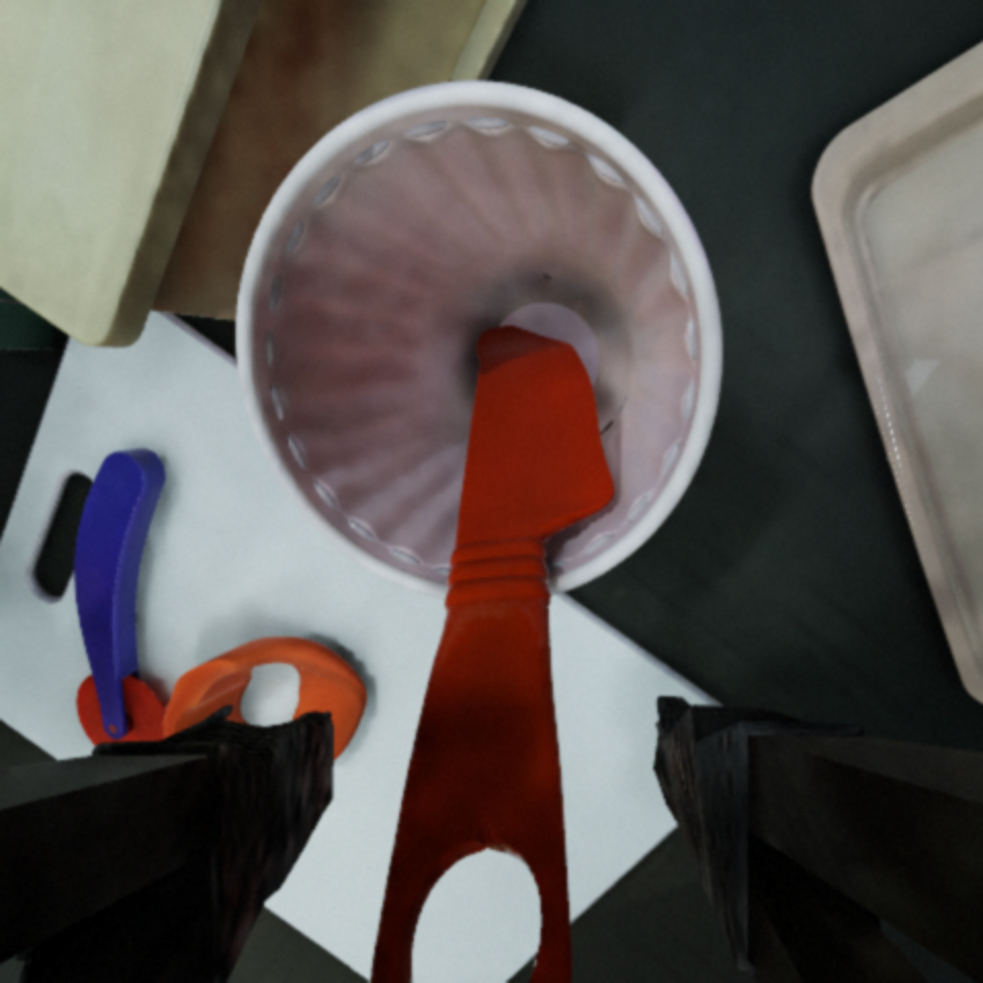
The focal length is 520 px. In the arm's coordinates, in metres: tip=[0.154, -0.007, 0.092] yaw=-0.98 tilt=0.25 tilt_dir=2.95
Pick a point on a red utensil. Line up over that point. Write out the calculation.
Red utensil: at (539, 400)
Where the gripper would land: (507, 698)
Error right in the image: about -0.007 m (as if seen from straight overhead; perspective puts the point's pixel right of the landing spot)
Error up in the image: about 0.046 m
Image right, in the arm's axes = (cos(yaw), sin(yaw)) = (cos(-0.98), sin(-0.98)) = (0.557, -0.830)
Image up, in the arm's axes = (-sin(yaw), cos(yaw)) = (0.830, 0.557)
Move = error right * image right + error up * image up = -0.007 * (0.557, -0.830) + 0.046 * (0.830, 0.557) = (0.034, 0.031) m
Target = tip + move = (0.154, -0.007) + (0.034, 0.031) = (0.188, 0.024) m
Length of the move = sqrt(0.034^2 + 0.031^2) = 0.046 m
Lined up already (within 0.02 m)? 0.046 >= 0.02, so no
